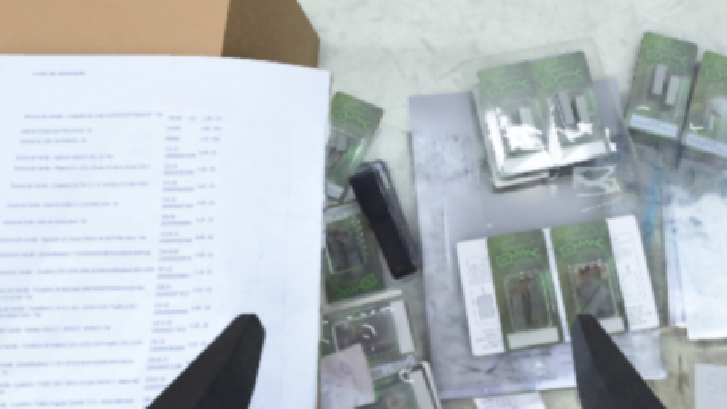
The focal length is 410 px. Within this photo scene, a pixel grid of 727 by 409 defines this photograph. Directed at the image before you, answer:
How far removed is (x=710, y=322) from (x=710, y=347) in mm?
25

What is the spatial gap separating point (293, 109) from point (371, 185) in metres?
0.11

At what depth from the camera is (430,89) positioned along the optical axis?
41.7 cm

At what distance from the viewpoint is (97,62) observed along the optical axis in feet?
0.97

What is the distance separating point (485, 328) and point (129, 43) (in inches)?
13.33

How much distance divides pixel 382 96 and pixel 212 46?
0.18 metres

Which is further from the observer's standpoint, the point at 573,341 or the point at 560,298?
the point at 560,298

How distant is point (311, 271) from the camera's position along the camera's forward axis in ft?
0.86

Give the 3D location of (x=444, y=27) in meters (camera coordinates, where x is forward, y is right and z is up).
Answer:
(0.423, 0.092, 0.186)

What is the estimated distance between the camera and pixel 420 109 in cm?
41.3

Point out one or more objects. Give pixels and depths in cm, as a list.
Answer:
- green blister cards (567, 116): 33.9 cm
- green blister card (517, 315): 33.6 cm

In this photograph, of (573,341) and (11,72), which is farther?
(11,72)

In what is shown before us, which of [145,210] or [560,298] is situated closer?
[145,210]

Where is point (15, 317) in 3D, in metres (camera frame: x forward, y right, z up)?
(0.278, -0.185, -0.063)

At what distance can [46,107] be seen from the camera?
298 millimetres

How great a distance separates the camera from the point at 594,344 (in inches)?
3.50

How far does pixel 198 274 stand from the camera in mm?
262

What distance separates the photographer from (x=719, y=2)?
35.8cm
